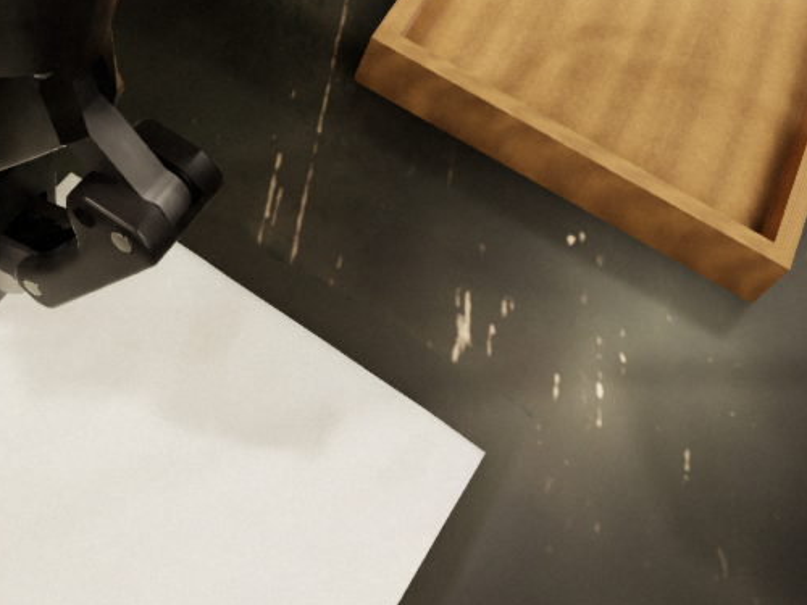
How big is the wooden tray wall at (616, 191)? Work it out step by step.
True span ≈ 17.0 cm
Opposite edges: (364, 51), (776, 280)
Apparent span = √((776 - 364)² + (280 - 51)²) = 471 px
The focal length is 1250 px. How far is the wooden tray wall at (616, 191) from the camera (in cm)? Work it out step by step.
Distance from the camera = focal length × true span / apparent span = 1250 × 17.0 / 471 = 45.1 cm
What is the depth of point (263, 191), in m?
0.442
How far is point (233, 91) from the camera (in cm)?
46.3
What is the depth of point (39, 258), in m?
0.287
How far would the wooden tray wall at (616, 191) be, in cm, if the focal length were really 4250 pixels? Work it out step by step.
Distance from the camera = focal length × true span / apparent span = 4250 × 17.0 / 471 = 153.4 cm
